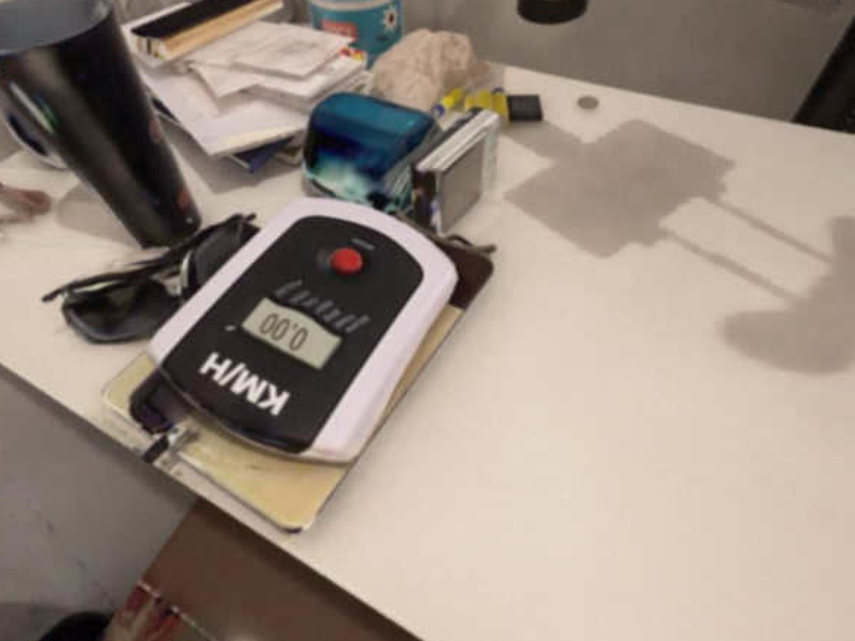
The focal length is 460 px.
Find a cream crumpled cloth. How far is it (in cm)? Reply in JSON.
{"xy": [417, 58], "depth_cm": 44.1}
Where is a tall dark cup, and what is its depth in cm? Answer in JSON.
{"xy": [61, 89], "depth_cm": 24.1}
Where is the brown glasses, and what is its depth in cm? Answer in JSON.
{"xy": [30, 196], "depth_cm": 37.0}
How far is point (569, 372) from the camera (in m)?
0.274
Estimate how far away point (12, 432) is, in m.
0.540
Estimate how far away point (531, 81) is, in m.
0.476
